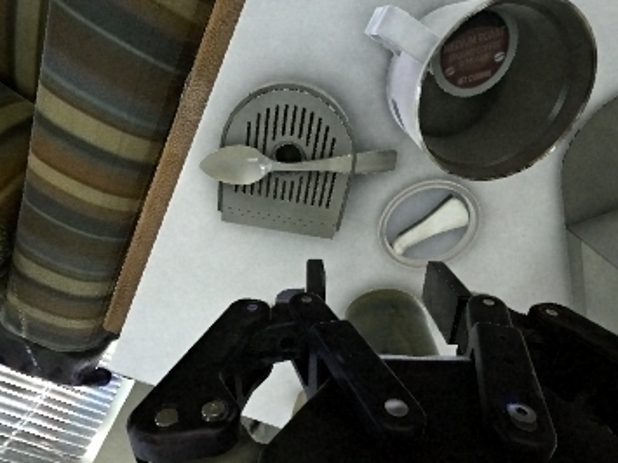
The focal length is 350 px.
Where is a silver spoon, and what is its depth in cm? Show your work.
Location: (235, 167)
Edge pixels: (198, 164), (351, 164)
Apparent size = 351 - 198 = 153 px
Actual size ≈ 11.8 cm
Distance = focal length × actual size / apparent size = 350 × 11.8 / 153 = 27.0 cm
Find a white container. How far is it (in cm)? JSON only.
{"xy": [545, 93], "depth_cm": 20.9}
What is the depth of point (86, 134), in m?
0.336
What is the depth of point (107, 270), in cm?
44.2
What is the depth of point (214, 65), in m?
0.293
